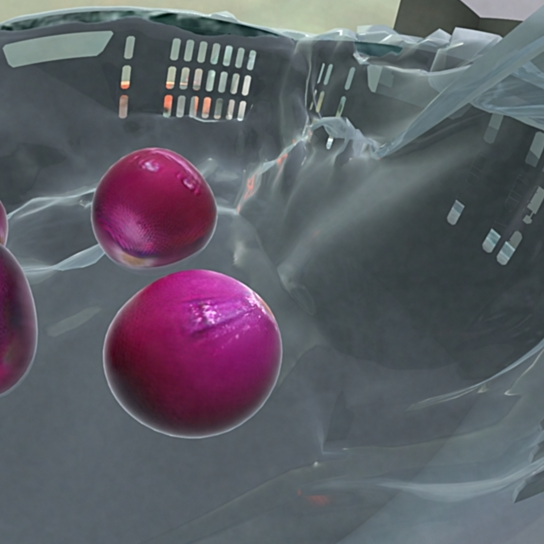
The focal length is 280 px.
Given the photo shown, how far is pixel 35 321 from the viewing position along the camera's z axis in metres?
0.10

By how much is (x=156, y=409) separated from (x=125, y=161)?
0.426 ft

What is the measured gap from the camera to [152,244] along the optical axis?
0.14 metres

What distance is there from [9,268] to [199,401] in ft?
0.33

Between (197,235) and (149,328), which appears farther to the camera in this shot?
(197,235)

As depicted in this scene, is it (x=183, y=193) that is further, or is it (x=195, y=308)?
(x=183, y=193)

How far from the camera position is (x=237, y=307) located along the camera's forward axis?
0.319ft

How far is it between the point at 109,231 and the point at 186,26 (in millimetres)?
242

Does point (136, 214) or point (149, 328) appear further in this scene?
point (136, 214)

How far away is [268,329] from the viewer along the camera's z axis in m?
0.10

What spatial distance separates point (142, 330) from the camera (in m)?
0.08

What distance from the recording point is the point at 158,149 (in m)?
0.15

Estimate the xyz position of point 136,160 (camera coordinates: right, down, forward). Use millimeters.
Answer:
(-76, -63, 134)

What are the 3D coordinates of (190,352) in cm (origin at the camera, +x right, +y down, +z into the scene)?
(-2.4, 2.4, 7.7)

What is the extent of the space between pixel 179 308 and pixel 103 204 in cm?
8.7

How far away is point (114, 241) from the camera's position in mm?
130

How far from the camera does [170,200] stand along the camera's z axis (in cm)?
13.7
